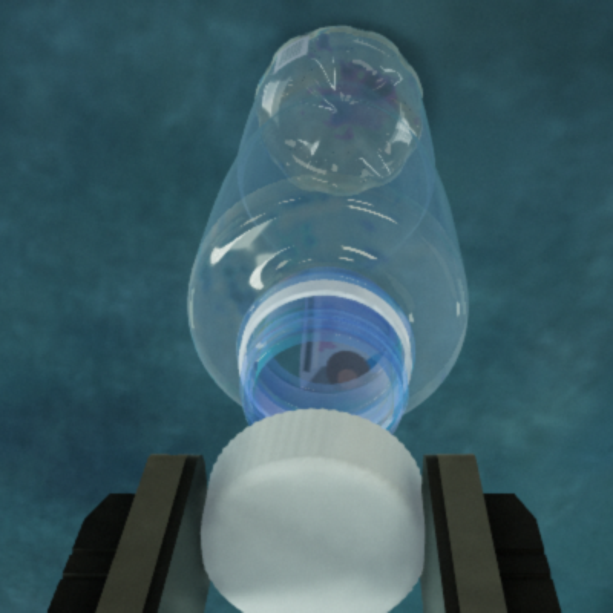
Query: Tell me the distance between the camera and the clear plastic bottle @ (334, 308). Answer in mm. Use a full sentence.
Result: The clear plastic bottle @ (334, 308) lies at roughly 154 mm from the camera.
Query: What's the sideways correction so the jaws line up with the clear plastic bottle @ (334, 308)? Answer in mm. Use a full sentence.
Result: For the fingers to line up with the clear plastic bottle @ (334, 308), the hand should shift 2 mm to the right.
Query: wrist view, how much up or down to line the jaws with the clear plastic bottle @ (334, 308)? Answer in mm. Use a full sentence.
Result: In the gripper frame, the vertical correction needed to align with the clear plastic bottle @ (334, 308) is 12 mm up.
